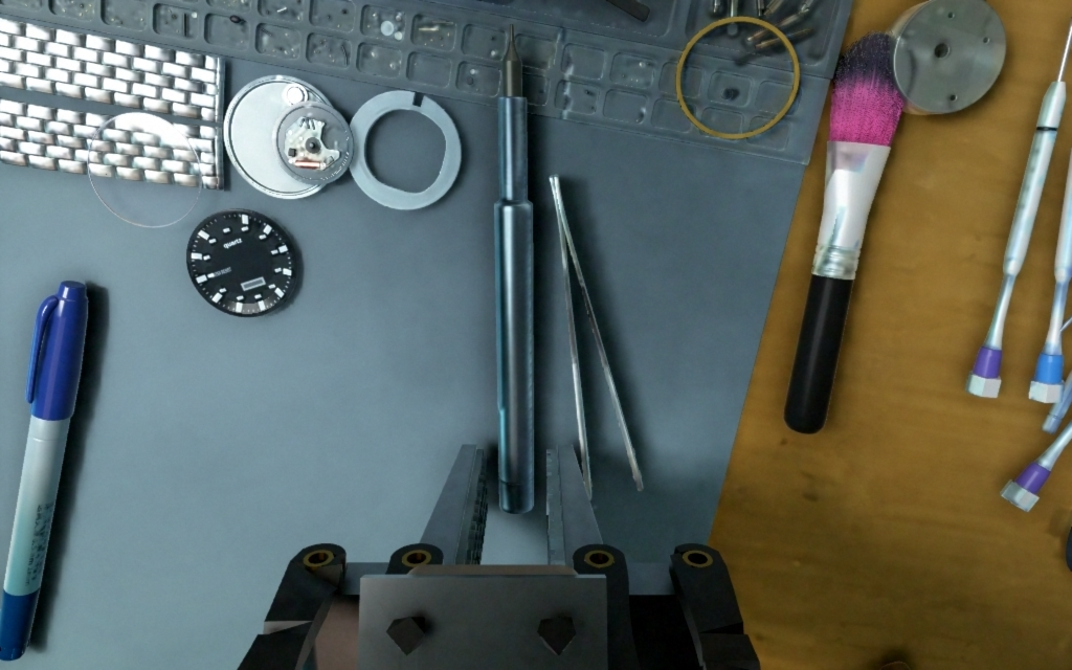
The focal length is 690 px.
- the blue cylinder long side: 43mm
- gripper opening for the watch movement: 22mm
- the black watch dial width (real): 33mm
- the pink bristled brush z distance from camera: 189mm
